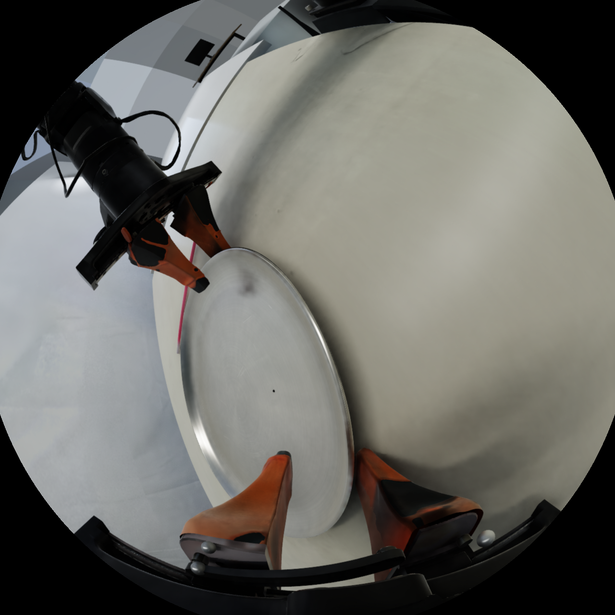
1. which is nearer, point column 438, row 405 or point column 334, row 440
point column 438, row 405
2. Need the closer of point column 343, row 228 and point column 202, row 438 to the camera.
point column 343, row 228
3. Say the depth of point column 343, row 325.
0.110 metres
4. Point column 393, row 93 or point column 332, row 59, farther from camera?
point column 332, row 59
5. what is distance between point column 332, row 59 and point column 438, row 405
0.272 metres
